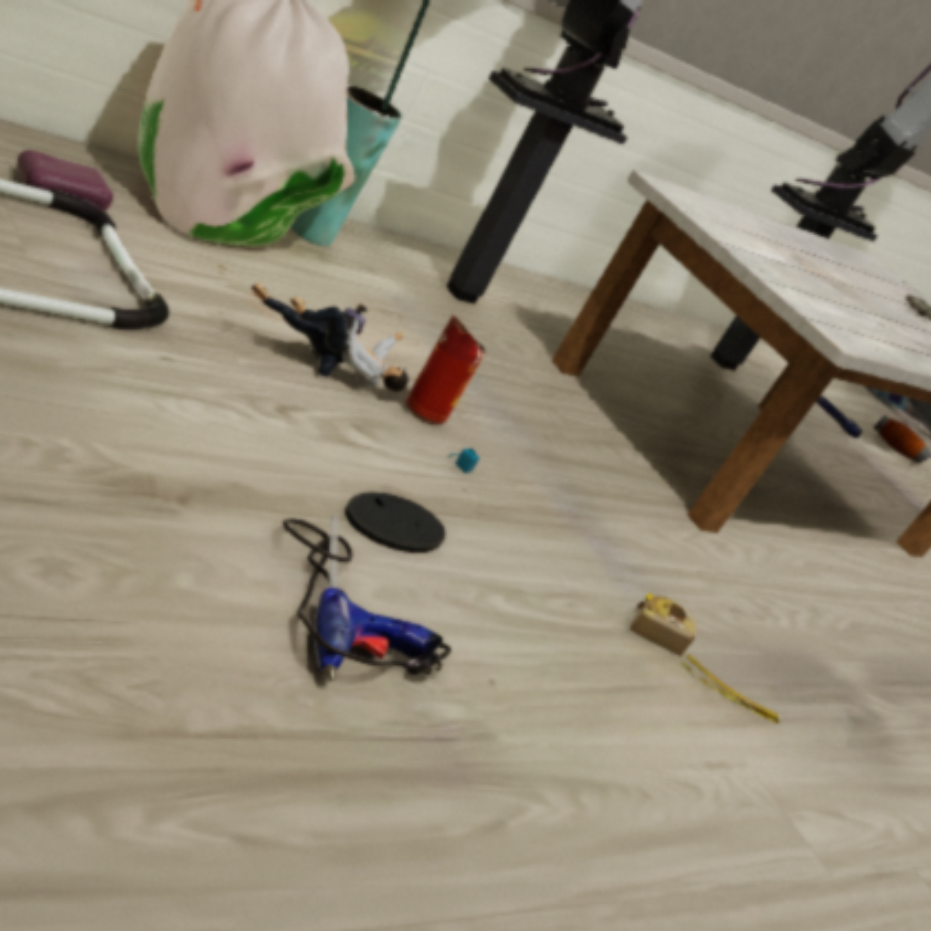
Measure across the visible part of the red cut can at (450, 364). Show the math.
Real size ≈ 12.3 cm
Edges: (419, 419), (469, 333)
Size in the image = √((469 - 419)² + (419 - 333)²) = 99 px
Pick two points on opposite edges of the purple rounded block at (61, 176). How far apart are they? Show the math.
Real size ≈ 11.6 cm
Edges: (17, 162), (112, 194)
Size in the image = √((112 - 17)² + (194 - 162)²) = 100 px
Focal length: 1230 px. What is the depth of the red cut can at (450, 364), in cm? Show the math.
Distance = focal length · real size / size in the image = 1230 · 12.3 / 99 = 152.8 cm
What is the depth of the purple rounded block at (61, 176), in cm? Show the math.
Distance = focal length · real size / size in the image = 1230 · 11.6 / 100 = 142.7 cm
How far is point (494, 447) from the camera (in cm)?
153.8
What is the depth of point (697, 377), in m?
2.138
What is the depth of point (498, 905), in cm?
91.9
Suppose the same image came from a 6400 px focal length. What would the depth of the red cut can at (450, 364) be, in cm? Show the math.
Distance = focal length · real size / size in the image = 6400 · 12.3 / 99 = 795.2 cm
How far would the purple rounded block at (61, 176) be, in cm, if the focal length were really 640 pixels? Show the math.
Distance = focal length · real size / size in the image = 640 · 11.6 / 100 = 74.2 cm
